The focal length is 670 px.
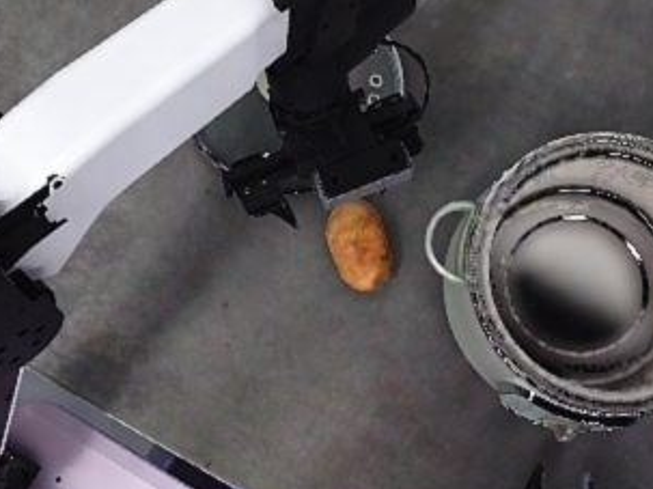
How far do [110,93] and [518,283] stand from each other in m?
0.44

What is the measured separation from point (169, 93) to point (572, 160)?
382 mm

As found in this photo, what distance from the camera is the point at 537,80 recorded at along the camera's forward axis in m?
0.73

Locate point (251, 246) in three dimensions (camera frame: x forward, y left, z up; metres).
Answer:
(0.697, 0.078, -0.003)

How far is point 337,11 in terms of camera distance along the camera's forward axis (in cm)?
38.8

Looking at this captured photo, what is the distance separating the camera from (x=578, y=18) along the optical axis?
742 millimetres

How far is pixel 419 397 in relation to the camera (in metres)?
0.66

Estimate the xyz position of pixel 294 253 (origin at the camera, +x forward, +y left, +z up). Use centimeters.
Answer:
(69.4, 3.3, -1.0)

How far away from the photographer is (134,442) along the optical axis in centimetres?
138.3

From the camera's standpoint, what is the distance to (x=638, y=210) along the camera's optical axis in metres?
0.64

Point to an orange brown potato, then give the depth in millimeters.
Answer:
(350, 242), 637 millimeters

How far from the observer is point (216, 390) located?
2.188ft

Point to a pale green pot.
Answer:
(570,339)

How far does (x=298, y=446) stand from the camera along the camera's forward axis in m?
0.65

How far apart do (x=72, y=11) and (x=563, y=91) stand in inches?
21.42

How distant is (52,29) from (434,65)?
0.42 meters
